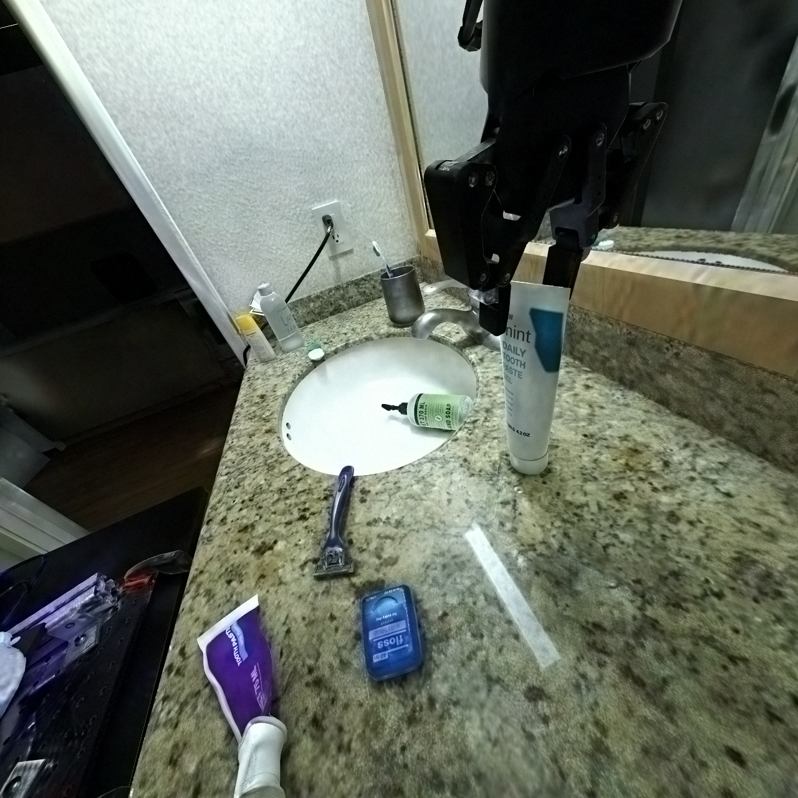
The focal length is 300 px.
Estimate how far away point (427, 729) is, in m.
0.187
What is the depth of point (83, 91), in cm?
55.5
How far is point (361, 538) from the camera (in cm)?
30.1
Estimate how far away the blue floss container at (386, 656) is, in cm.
21.6
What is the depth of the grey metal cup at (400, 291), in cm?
68.8
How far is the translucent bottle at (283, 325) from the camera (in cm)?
68.0
